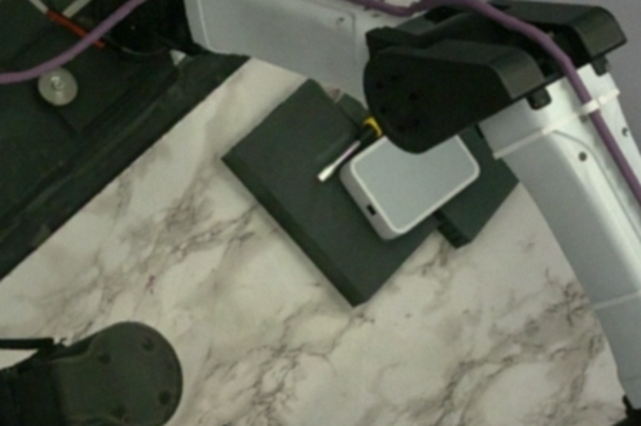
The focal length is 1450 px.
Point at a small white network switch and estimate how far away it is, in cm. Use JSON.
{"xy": [384, 186], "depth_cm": 113.5}
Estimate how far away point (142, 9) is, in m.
1.031
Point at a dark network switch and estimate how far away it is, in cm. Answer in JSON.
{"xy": [351, 240], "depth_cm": 113.3}
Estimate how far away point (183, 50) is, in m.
1.021
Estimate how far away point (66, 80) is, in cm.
108.8
